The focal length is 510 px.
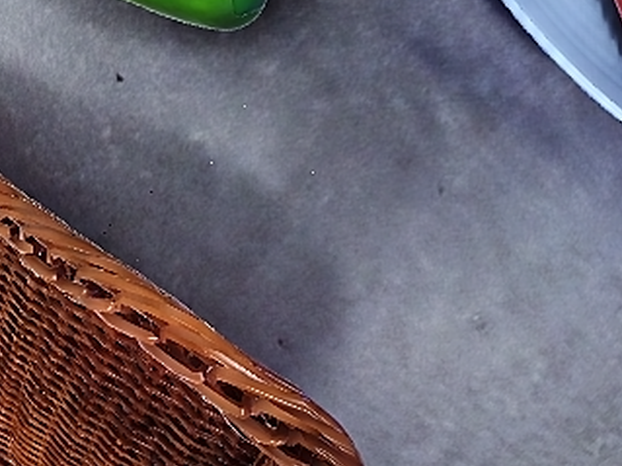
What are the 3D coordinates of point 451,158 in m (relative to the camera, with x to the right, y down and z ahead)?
(0.042, -0.021, 0.146)

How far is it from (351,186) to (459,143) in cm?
3.5

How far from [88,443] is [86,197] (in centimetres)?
10.3

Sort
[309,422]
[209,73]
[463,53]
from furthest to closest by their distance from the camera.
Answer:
[209,73]
[463,53]
[309,422]

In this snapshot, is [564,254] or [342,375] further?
[342,375]

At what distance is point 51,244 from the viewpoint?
0.116 metres

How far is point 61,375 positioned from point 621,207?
0.208 m

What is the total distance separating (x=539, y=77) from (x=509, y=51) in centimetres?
1.1

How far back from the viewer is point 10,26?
0.586 feet

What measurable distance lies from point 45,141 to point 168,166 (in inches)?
2.35

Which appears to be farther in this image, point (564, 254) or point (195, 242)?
point (195, 242)

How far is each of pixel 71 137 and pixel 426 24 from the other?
0.135 metres

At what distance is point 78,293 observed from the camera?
111mm

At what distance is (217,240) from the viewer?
0.557 ft

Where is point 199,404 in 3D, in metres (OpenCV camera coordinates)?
(-0.036, 0.059, 0.166)

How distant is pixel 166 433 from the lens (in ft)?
0.565

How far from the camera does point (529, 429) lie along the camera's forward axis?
15.2 centimetres

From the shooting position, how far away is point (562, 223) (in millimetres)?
140

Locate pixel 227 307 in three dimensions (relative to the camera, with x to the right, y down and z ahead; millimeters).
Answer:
(-28, 26, 173)

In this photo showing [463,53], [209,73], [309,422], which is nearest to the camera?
[309,422]

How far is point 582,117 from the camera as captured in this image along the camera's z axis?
133mm

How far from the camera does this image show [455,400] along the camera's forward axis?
15.7 centimetres
